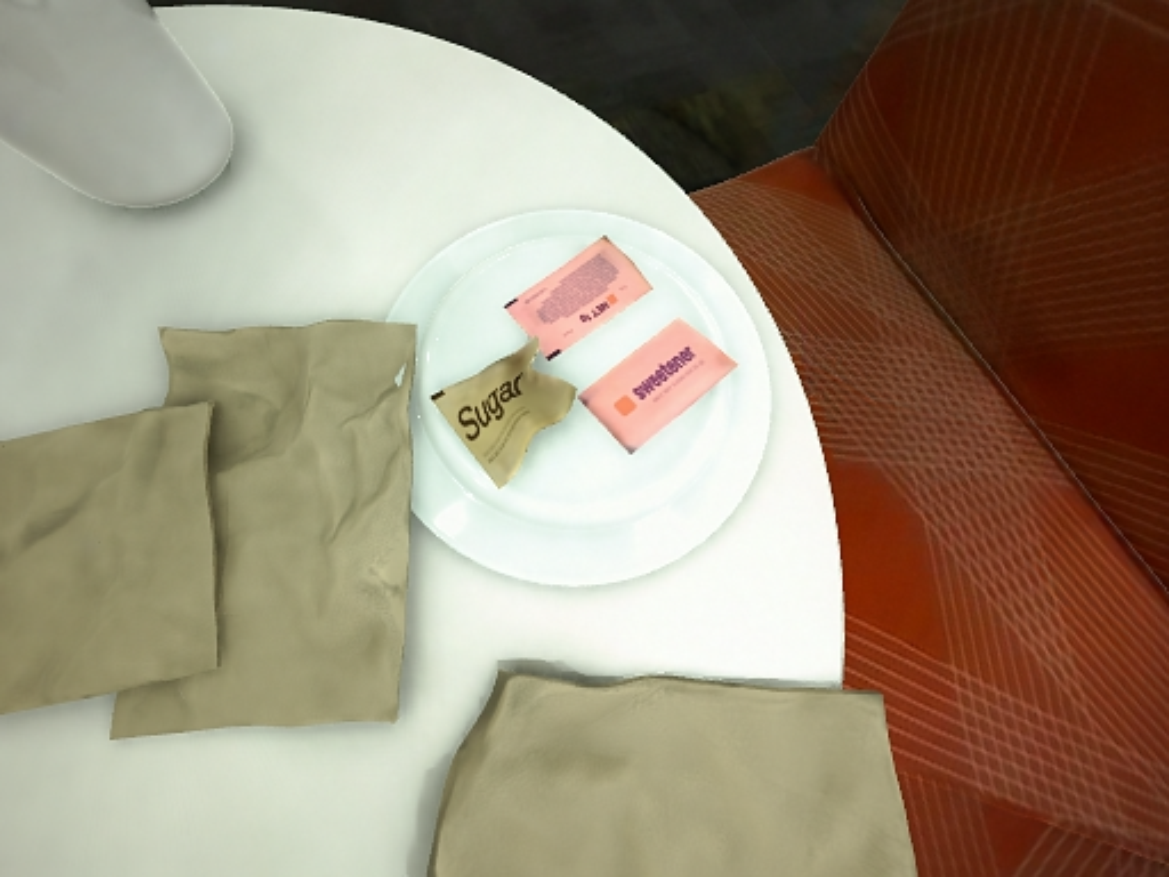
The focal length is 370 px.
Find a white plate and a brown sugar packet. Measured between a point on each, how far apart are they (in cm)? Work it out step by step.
White plate: pixel (576, 494), depth ≈ 15.2 cm
Brown sugar packet: pixel (485, 421), depth ≈ 15.2 cm
Gap across the image ≈ 4.8 cm
Depth gap = 15.2 - 15.2 = 0.0 cm
Straight-line distance = √(gap across the image² + depth gap²) = √(4.8² + 0.0²) = 4.8 cm
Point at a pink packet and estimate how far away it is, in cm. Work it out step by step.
Pixel: (606, 277)
Opposite edges: (527, 333), (631, 260)
Apparent span = √((631 - 527)² + (333 - 260)²) = 127 px
True span ≈ 6.2 cm
Depth = focal length · true span / apparent span = 370 · 6.2 / 127 = 18.1 cm
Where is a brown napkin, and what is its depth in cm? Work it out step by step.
Pixel: (316, 530)
Opposite edges: (255, 725), (274, 327)
Apparent span = √((274 - 255)² + (725 - 327)²) = 398 px
True span ≈ 16.2 cm
Depth = focal length · true span / apparent span = 370 · 16.2 / 398 = 15.1 cm
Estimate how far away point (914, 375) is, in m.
0.50
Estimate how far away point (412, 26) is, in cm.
127.7
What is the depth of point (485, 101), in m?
0.22
